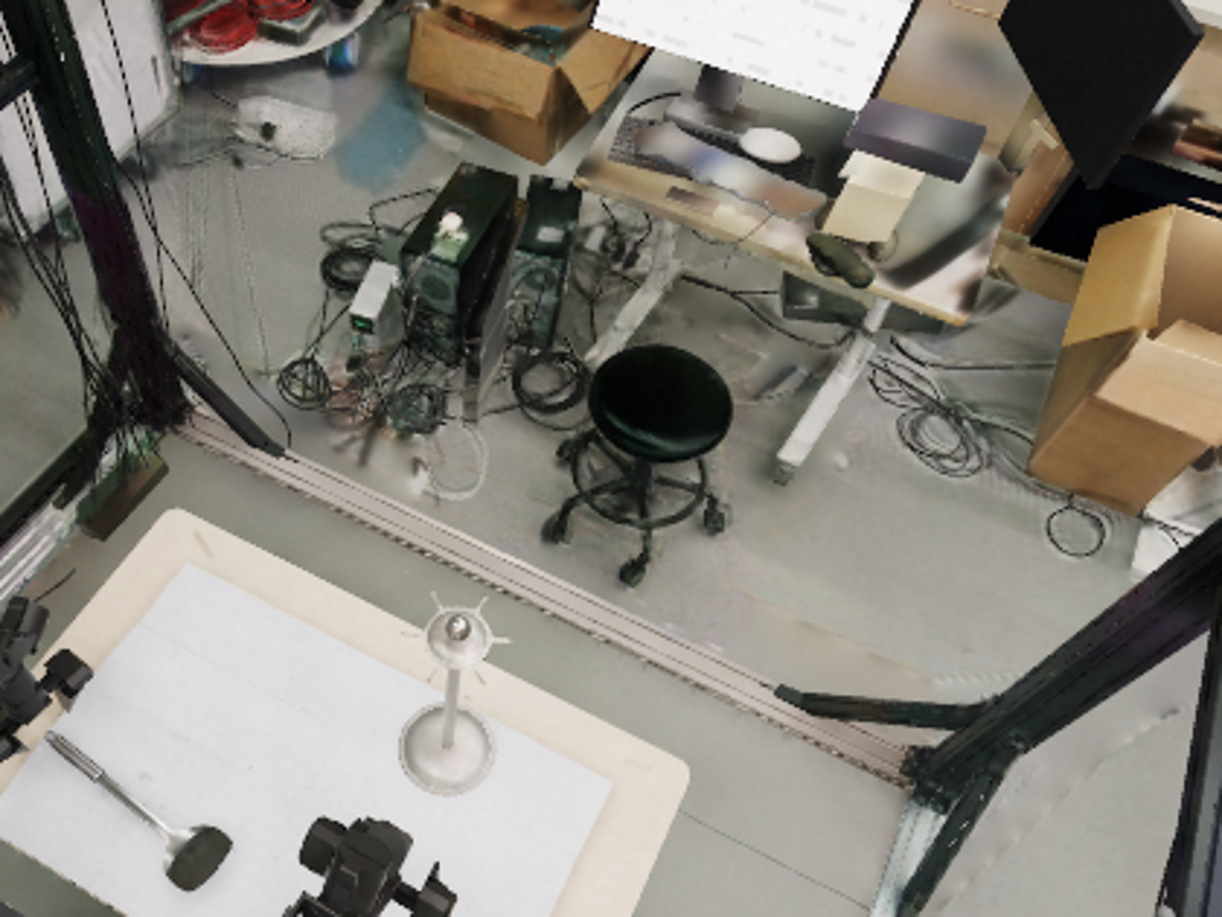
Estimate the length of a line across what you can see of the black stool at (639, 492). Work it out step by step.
True size ≈ 58.0 cm
Endpoints: (632, 590), (651, 343)
Apparent size = √((651 − 632)² + (590 − 343)²) = 248 px
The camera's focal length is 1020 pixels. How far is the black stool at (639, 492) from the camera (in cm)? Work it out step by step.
Depth = focal length × true size / apparent size = 1020 × 58.0 / 248 = 238.5 cm
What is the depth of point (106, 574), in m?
2.46
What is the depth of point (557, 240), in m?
2.60
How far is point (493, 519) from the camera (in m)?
2.57
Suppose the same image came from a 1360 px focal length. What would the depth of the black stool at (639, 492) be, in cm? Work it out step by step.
Depth = focal length × true size / apparent size = 1360 × 58.0 / 248 = 318.1 cm
